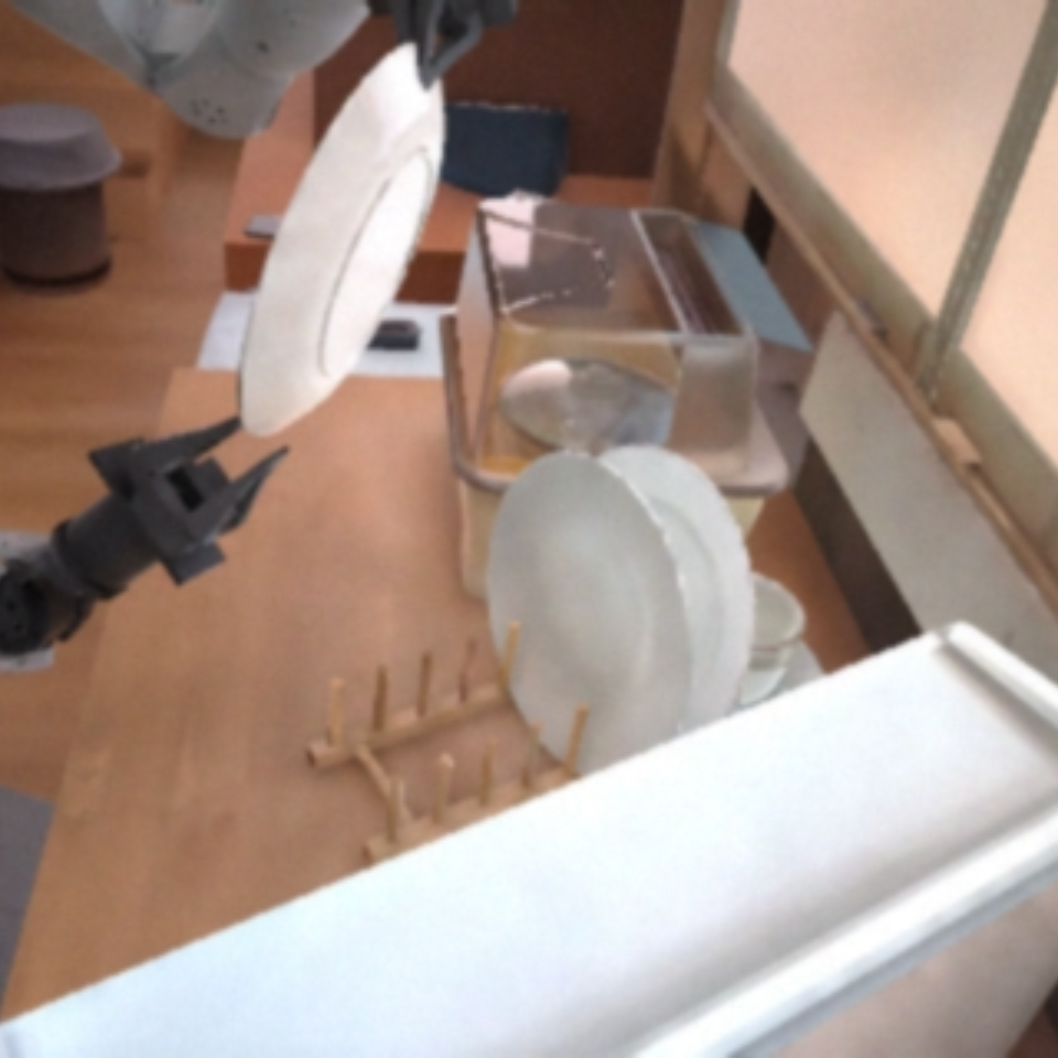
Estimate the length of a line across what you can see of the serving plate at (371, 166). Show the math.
True size ≈ 22.2 cm
Edge pixels: (250, 432), (422, 88)
Size in the image = √((422 − 250)² + (432 − 88)²) = 385 px
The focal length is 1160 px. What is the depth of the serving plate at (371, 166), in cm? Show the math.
Distance = focal length × true size / size in the image = 1160 × 22.2 / 385 = 66.9 cm
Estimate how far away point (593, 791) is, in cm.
58.1
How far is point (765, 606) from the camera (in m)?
1.027
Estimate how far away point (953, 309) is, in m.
0.875
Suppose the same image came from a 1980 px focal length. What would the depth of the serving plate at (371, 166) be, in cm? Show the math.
Distance = focal length × true size / size in the image = 1980 × 22.2 / 385 = 114.2 cm
